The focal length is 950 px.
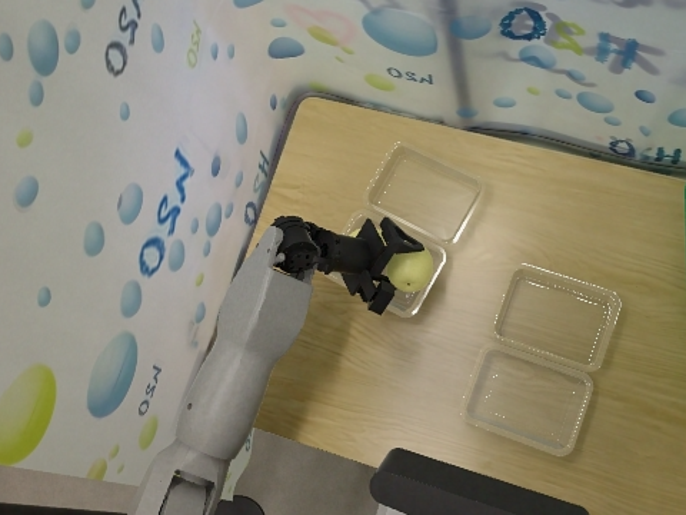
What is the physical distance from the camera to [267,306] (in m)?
1.334

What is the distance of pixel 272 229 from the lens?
1.358 meters

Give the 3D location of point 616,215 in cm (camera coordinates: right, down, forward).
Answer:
(45.3, -7.0, 157.7)

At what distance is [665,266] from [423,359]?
0.417 m

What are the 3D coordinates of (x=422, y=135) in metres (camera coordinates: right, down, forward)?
(0.140, -0.216, 1.686)

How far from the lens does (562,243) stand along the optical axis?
158.1 cm

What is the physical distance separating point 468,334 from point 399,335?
0.114 meters

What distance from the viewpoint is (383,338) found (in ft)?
5.228

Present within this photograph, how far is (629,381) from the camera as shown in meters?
1.498

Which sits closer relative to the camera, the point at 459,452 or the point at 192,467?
the point at 192,467

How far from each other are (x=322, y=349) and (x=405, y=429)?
19.4 centimetres

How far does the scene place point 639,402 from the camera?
58.48 inches

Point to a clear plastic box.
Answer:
[533,314]

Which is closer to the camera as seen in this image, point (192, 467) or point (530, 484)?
point (192, 467)

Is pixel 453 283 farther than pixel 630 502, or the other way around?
pixel 453 283

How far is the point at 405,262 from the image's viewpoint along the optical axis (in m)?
1.469

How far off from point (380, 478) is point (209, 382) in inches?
24.19

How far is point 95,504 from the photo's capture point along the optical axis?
7.795 ft
